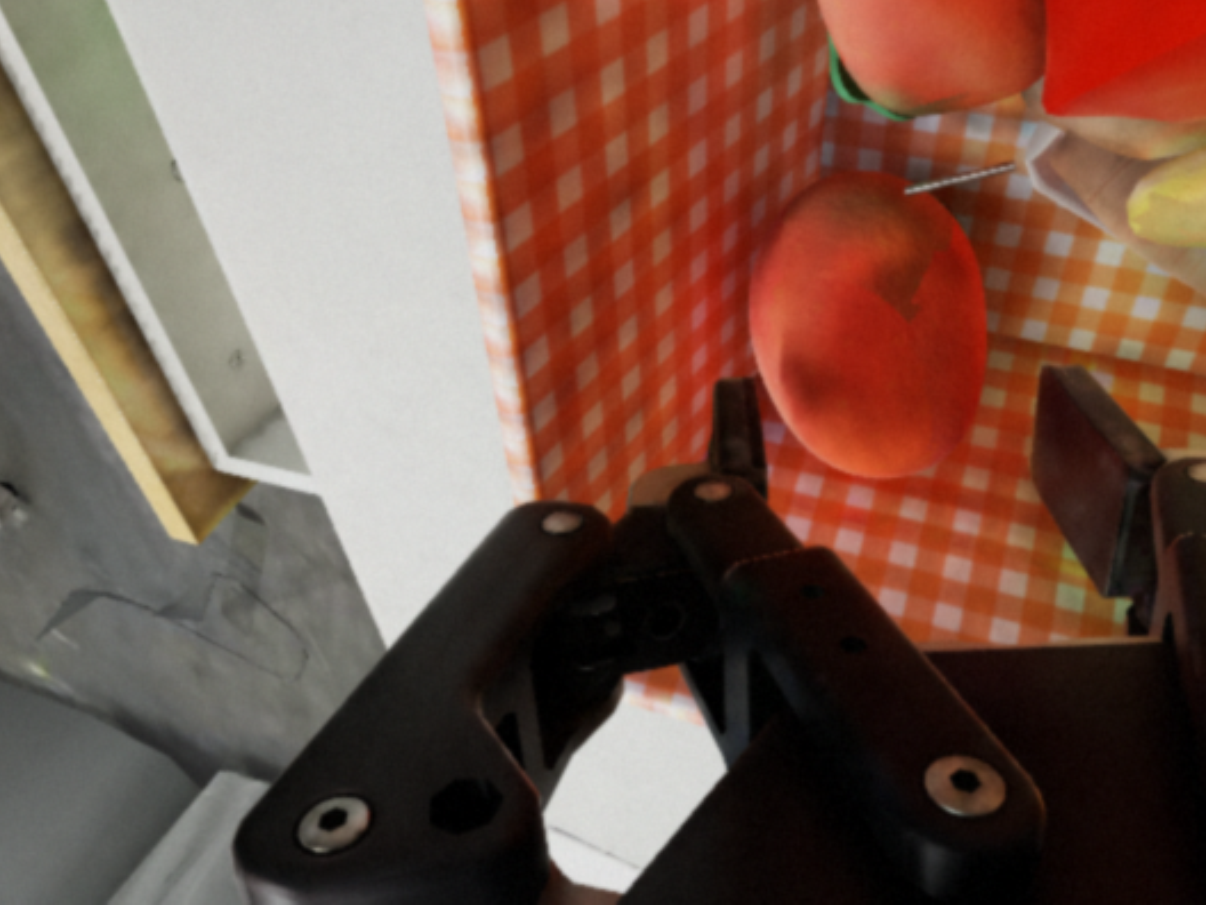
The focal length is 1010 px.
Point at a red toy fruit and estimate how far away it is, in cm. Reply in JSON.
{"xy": [871, 369], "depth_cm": 17.0}
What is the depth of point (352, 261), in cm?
28.1
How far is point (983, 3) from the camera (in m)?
0.13
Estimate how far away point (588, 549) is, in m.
0.12
